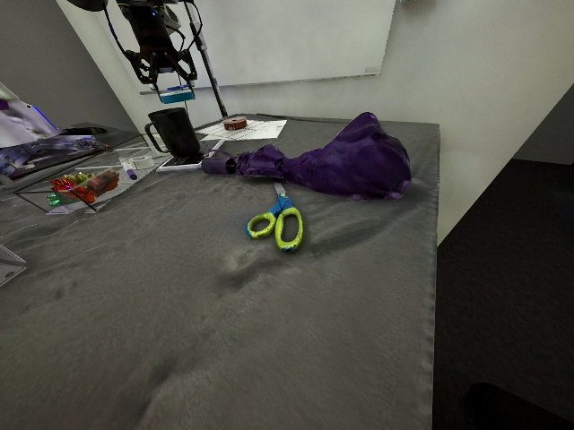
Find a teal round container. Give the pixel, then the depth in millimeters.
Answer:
(186, 95), 432 millimeters

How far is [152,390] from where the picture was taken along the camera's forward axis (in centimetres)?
13.2

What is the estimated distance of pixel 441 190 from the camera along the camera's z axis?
609 mm

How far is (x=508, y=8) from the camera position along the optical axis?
351 mm

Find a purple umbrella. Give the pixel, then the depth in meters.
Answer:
[364,140], 0.254 meters

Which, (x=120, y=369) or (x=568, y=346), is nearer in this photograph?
(x=120, y=369)

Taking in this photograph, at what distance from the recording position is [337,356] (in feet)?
0.44

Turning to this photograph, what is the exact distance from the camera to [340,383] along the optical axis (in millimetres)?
124

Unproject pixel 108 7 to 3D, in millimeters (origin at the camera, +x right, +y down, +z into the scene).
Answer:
(-1081, -1254, 1006)

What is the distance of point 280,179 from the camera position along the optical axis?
35.3cm

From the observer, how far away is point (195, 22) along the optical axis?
0.63 m

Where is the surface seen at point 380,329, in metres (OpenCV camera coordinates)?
(0.082, 0.101, 0.147)

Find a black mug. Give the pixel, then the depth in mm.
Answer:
(172,122), 386 mm

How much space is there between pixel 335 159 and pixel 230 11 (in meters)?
0.85

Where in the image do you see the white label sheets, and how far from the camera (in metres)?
(216, 132), 0.666 metres

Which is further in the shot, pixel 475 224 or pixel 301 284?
pixel 475 224

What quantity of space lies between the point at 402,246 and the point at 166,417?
0.874ft

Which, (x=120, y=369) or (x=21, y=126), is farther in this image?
(x=21, y=126)

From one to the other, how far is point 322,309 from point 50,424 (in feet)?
0.73

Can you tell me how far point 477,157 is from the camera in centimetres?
50.7

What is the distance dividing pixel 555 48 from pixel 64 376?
92.0 centimetres

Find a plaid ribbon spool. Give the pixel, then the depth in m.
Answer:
(231,122), 0.649 m
